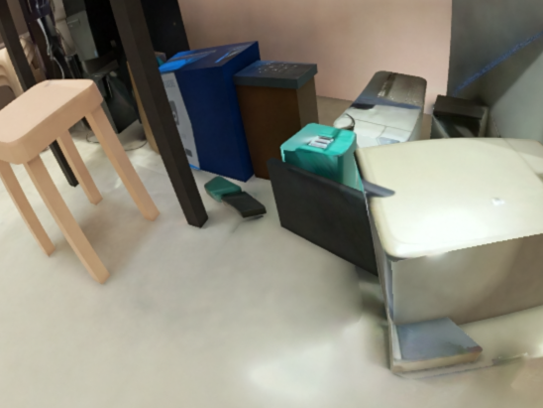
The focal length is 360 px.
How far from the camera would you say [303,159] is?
0.75 m

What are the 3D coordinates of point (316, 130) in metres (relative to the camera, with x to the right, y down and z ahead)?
(0.102, -0.165, 0.792)

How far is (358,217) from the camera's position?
0.68 metres

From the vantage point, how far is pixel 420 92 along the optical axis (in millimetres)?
917

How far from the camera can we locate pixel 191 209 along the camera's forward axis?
2.976ft

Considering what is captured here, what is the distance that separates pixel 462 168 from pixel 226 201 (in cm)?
61.7

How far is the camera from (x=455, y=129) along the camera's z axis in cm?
88.8

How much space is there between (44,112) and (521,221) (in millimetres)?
937

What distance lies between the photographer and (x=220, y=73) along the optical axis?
2.742ft

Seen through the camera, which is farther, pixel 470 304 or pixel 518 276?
pixel 470 304

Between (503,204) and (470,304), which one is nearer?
(503,204)

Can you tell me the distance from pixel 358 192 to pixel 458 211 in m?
0.20

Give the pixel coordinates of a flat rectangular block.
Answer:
(432, 337)

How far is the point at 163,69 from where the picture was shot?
1.04 meters

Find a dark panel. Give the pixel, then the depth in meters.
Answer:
(333, 225), 0.747 meters

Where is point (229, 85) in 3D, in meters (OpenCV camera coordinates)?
(-0.108, -0.296, 0.865)

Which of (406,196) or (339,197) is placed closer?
(406,196)

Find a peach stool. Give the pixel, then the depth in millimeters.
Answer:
(10, 137), 590 millimeters

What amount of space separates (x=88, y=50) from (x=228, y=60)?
834mm

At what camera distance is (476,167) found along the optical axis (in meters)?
0.58
